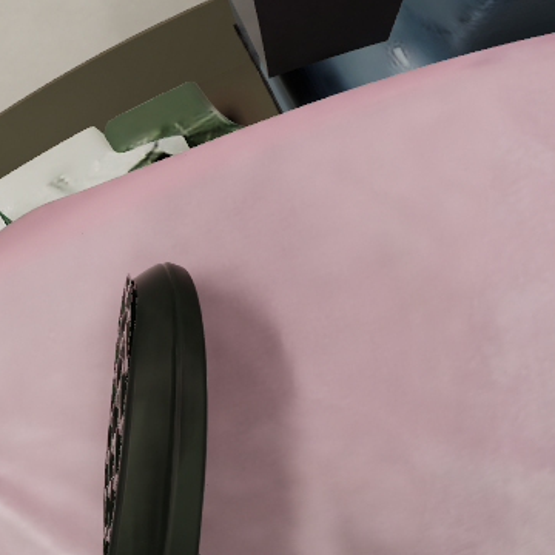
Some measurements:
pixel (532, 349) vs pixel (353, 3) nearer camera:
pixel (532, 349)
pixel (292, 341) vs pixel (335, 5) nearer camera:
pixel (292, 341)
camera range to pixel (285, 168):
20.4 cm
pixel (449, 457) camera distance:
20.5 cm
pixel (532, 79) depth:
19.8 cm
